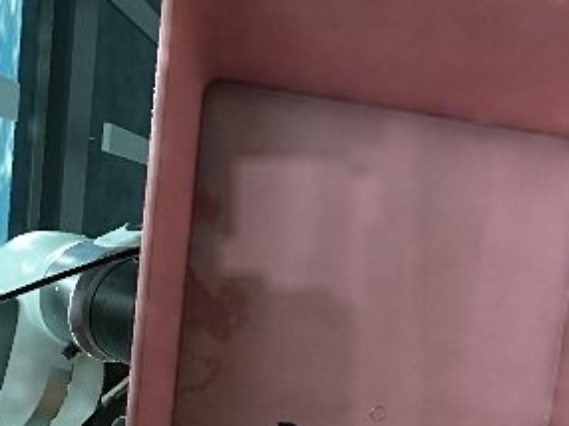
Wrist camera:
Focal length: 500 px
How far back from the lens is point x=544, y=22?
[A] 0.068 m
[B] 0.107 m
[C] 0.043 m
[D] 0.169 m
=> [D]
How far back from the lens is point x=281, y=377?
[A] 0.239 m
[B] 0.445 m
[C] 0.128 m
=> [A]
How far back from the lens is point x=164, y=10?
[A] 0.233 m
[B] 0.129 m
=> [B]
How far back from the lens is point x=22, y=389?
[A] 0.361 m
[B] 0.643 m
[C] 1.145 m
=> [A]
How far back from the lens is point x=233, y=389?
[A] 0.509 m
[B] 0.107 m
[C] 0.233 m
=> [C]
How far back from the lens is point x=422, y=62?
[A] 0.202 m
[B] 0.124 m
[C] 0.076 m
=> [A]
